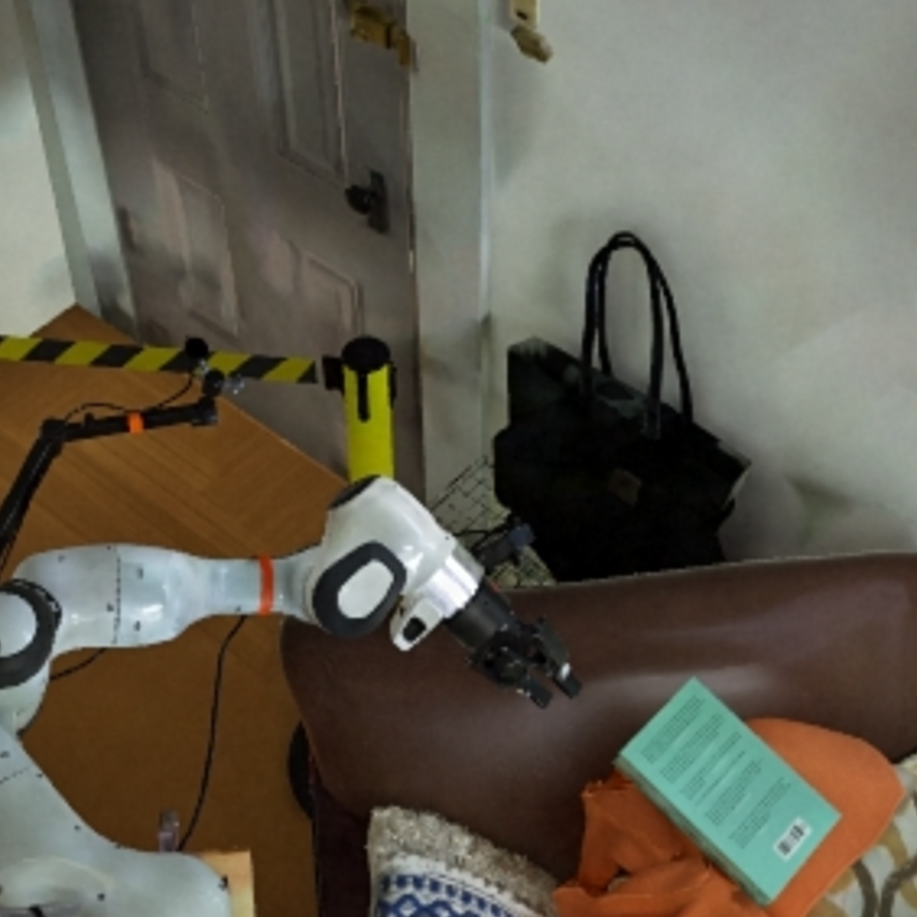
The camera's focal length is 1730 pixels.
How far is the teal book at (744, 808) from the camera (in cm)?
194.5
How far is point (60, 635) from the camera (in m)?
1.803
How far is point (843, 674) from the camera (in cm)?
226.2
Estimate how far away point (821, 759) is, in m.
2.132
